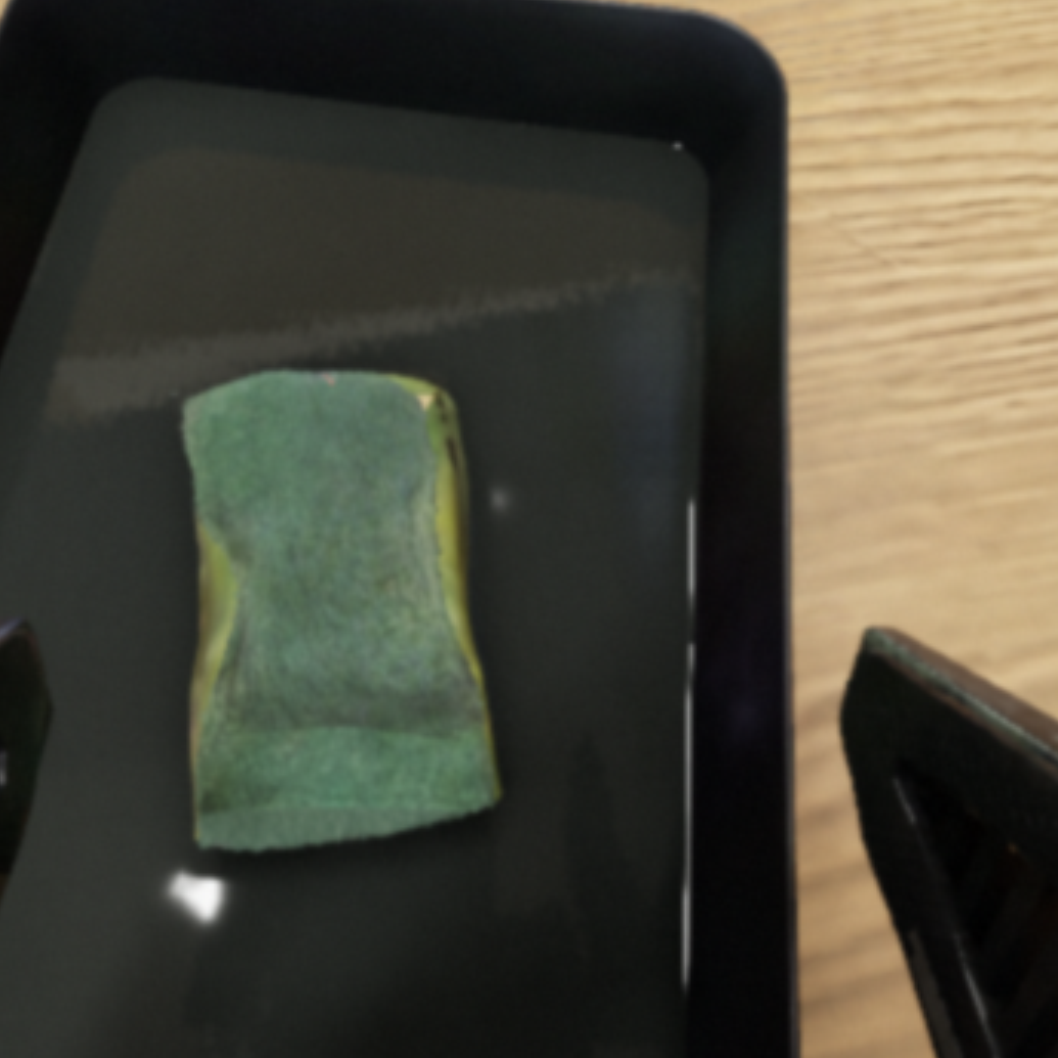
In camera coordinates, the green sponge at (295, 467) has a depth of 18 centimetres.
The physical length of the green sponge at (295, 467) comes to roughly 9 centimetres.
